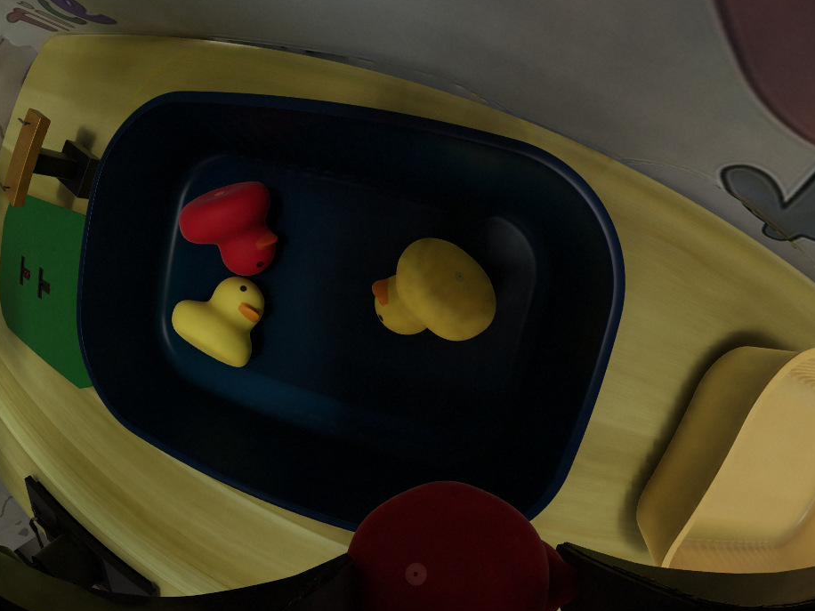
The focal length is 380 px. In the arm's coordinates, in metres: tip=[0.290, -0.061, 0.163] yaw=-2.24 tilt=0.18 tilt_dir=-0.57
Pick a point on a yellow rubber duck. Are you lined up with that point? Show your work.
Yellow rubber duck: pixel (452, 277)
Spot straight below the gripper: (460, 404)
Gap right in the picture ~ -0.004 m
Gap up in the picture ~ 0.066 m
Picture right, in the arm's axes = (cos(yaw), sin(yaw)) = (cos(-2.24), sin(-2.24)) = (-0.620, -0.784)
Picture up, in the arm's axes = (-sin(yaw), cos(yaw)) = (0.784, -0.620)
Move = gap right * picture right + gap up * picture up = -0.004 * (-0.620, -0.784) + 0.066 * (0.784, -0.620) = (0.054, -0.038) m
New position = tip + move = (0.290, -0.061) + (0.054, -0.038) = (0.344, -0.099) m
Length of the move = sqrt(0.054**2 + (-0.038)**2) = 0.066 m
Lined up (within 0.02 m)? 0.066 >= 0.02, so no
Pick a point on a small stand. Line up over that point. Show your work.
Small stand: pixel (83, 163)
Spot straight below the gripper: (460, 404)
Gap right in the picture ~ -0.261 m
Gap up in the picture ~ 0.144 m
Picture right, in the arm's axes = (cos(yaw), sin(yaw)) = (cos(-2.24), sin(-2.24)) = (-0.620, -0.784)
Picture up, in the arm's axes = (-sin(yaw), cos(yaw)) = (0.784, -0.620)
Move = gap right * picture right + gap up * picture up = -0.261 * (-0.620, -0.784) + 0.144 * (0.784, -0.620) = (0.275, 0.115) m
New position = tip + move = (0.290, -0.061) + (0.275, 0.115) = (0.565, 0.054) m
Length of the move = sqrt(0.275**2 + 0.115**2) = 0.298 m
Lined up already (within 0.02 m)? 0.298 >= 0.02, so no
